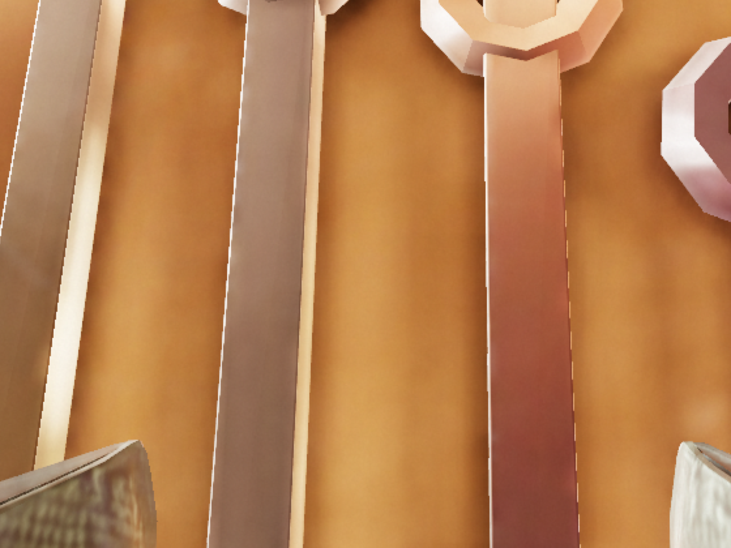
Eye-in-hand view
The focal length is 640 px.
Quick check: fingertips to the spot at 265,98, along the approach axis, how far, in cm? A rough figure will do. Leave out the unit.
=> 16
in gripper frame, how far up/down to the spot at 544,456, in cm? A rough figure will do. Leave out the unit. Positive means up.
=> -6
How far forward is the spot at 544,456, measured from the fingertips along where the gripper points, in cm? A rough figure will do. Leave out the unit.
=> 10
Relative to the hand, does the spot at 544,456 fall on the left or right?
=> right
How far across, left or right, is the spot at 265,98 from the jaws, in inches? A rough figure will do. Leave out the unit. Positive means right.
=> -2
